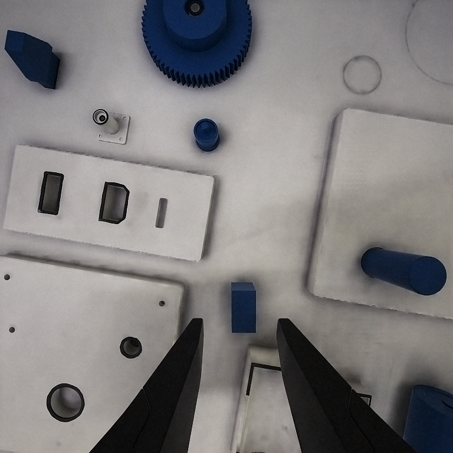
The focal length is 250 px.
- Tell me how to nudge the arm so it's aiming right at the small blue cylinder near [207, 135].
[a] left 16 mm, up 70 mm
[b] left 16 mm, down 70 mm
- [a]
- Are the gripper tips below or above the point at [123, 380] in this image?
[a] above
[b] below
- [a]
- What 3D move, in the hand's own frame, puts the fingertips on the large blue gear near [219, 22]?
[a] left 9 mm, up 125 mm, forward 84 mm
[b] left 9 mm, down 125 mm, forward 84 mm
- [a]
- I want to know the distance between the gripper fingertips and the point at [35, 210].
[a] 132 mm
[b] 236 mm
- [a]
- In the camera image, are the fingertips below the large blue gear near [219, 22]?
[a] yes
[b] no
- [a]
